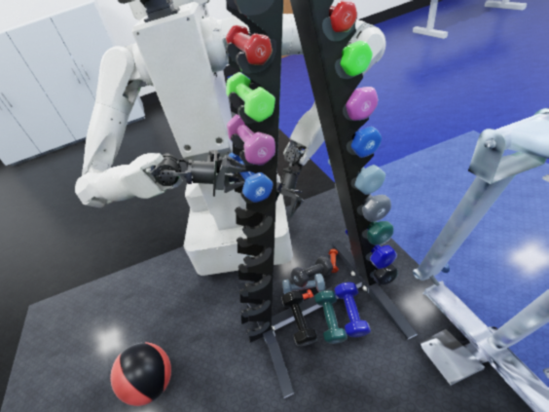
[request] Of the grey hex dumbbell at (370, 211) and the grey dumbbell at (297, 278), which sits deeper in the scene?
[reply] the grey dumbbell
[request] i need the depth for the purple dumbbell at (254, 142)
[reply] 68.7 centimeters
[request] Wider than 6 centimeters? I mean the grey hex dumbbell at (370, 211).
[reply] yes
[request] I'm trying to tell which is farther from the camera, the blue hex dumbbell at (371, 137) or the red dumbbell at (241, 40).
[reply] the blue hex dumbbell
[request] Depth reading at the blue dumbbell at (255, 186)?
[reply] 75.2 centimeters
